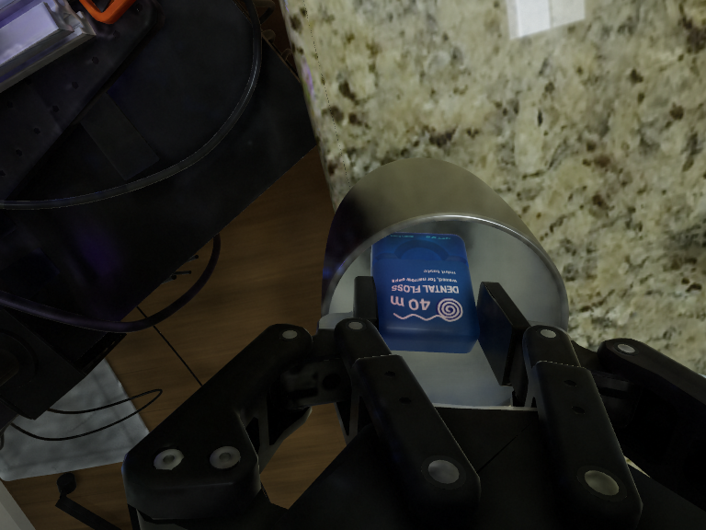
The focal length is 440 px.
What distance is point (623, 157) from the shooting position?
227mm

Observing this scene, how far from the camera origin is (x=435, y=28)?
0.681 ft

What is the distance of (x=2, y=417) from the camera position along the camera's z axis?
461 mm

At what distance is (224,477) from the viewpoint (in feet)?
0.245

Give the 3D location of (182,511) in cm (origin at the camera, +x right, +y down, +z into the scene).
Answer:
(-2.9, 4.2, 7.4)

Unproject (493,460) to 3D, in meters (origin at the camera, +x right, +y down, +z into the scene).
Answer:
(0.026, 0.037, 0.084)

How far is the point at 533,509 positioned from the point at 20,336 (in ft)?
1.610

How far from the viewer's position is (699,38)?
20.6 centimetres

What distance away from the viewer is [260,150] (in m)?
0.345

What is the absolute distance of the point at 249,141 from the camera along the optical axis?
342 millimetres

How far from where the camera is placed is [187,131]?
0.341m

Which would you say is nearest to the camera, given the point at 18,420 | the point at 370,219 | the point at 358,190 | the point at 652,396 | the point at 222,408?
the point at 222,408

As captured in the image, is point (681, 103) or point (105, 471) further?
point (105, 471)

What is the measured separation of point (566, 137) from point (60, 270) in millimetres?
414

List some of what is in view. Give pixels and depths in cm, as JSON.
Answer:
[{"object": "cord", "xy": [85, 199], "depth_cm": 31.1}]

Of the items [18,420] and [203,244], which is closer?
[203,244]

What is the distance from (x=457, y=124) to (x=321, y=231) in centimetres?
90.8

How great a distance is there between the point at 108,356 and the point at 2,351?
3.246 ft
